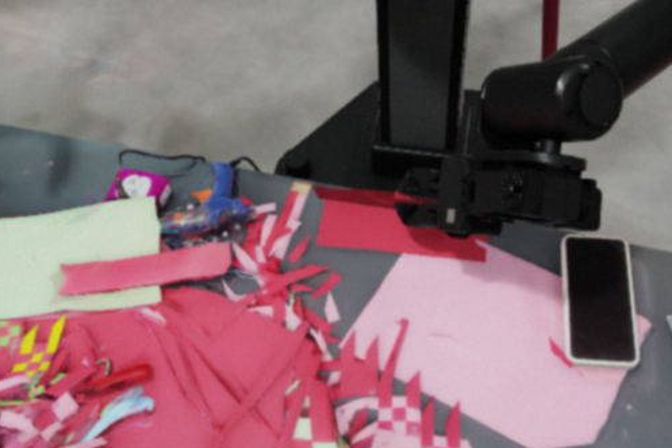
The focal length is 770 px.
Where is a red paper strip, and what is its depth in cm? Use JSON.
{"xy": [127, 275], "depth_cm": 90.2}
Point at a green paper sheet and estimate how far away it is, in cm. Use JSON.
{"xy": [85, 230], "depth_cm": 92.3}
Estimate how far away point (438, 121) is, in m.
1.40
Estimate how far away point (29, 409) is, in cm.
81.1
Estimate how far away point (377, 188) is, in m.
1.50
